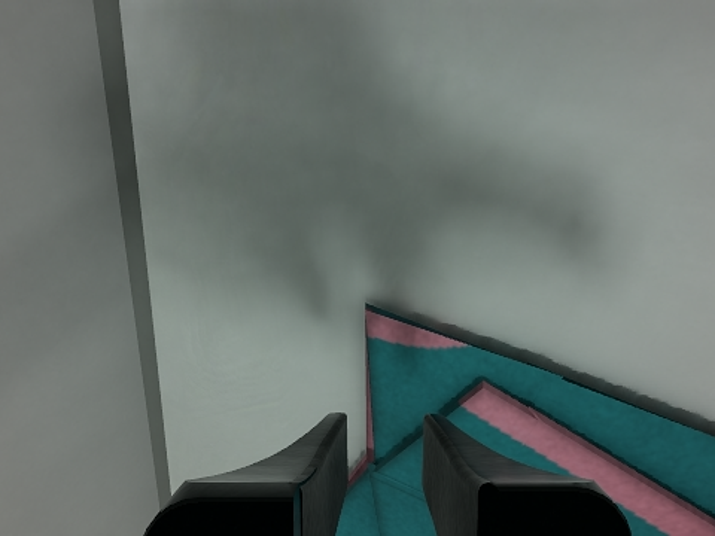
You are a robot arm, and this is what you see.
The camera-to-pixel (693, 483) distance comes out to 0.136m.
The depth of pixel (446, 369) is 0.153m.
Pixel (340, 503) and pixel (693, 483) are 0.125m apart.
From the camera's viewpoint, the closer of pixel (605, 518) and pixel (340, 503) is pixel (605, 518).
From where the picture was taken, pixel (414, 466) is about 0.175m away.
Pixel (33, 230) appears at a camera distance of 0.164m.
